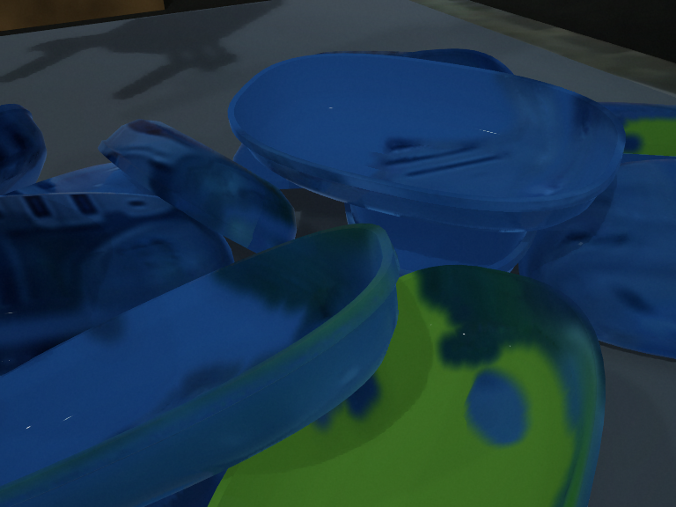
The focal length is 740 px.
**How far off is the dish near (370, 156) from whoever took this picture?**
22.8 cm.

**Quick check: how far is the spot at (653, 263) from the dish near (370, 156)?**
8.7 cm.

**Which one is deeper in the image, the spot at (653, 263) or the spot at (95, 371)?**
The spot at (653, 263).

